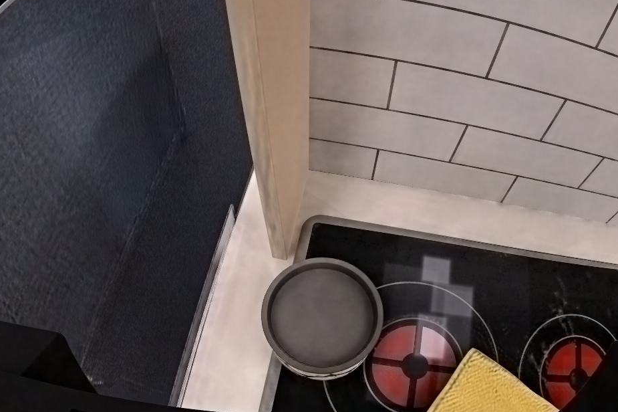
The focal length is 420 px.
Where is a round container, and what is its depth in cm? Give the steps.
Location: (298, 322)
Edges: (278, 274), (364, 359)
Size in pixels = √((364 − 278)² + (359 − 274)²) = 121 px
Physical size ≈ 6.5 cm
Distance from the camera = focal length × physical size ÷ size in pixels = 420 × 6.5 ÷ 121 = 22.6 cm
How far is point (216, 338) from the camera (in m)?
0.24
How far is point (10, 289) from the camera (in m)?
0.26
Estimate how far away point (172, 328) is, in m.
0.70
